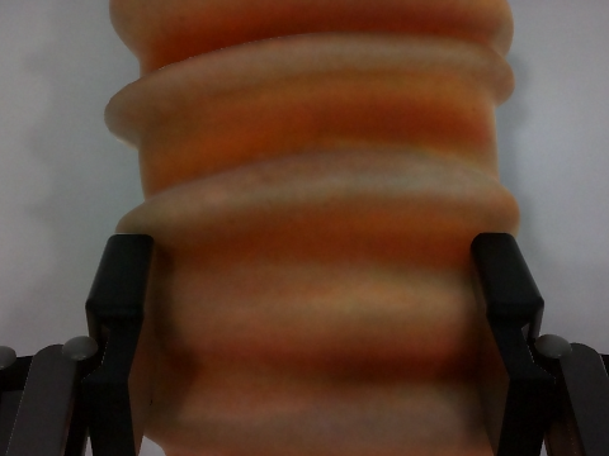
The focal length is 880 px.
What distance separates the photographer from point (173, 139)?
0.135 metres

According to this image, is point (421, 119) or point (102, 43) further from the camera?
point (102, 43)

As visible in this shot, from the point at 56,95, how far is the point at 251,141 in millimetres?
103

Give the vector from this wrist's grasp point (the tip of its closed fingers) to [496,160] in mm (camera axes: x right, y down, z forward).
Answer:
(30, -21, 7)

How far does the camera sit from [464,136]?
13.5 centimetres

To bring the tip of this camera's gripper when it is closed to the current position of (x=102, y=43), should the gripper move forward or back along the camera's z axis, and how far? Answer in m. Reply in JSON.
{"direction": "forward", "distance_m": 0.080}

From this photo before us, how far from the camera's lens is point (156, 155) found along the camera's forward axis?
138 mm

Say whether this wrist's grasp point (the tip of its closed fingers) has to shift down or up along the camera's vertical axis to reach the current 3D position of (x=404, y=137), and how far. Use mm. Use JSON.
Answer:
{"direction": "up", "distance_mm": 23}

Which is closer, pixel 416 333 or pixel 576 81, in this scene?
pixel 416 333

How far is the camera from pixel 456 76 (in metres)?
0.136

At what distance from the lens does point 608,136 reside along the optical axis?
203 millimetres

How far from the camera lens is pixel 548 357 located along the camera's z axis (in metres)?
0.117

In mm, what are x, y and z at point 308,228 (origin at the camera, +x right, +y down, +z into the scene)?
(1, 0, 127)

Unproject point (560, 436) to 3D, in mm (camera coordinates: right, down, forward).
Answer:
(31, 26, 109)

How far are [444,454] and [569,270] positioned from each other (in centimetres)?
9.4

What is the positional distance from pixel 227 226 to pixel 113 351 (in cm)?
2.7

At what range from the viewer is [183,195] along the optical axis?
4.94 inches

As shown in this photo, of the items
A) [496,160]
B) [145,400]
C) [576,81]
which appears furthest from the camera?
[576,81]

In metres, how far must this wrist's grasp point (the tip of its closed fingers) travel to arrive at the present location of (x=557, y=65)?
0.102

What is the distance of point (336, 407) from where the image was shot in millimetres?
118

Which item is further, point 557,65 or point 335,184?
point 557,65

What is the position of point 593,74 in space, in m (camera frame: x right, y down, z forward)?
(0.066, -0.035, 0.205)

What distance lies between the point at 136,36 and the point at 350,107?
38 mm

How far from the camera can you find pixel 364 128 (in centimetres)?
12.9

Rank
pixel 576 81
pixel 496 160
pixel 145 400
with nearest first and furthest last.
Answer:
pixel 145 400, pixel 496 160, pixel 576 81

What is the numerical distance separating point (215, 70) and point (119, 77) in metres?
0.094

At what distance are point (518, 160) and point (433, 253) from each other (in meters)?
0.084
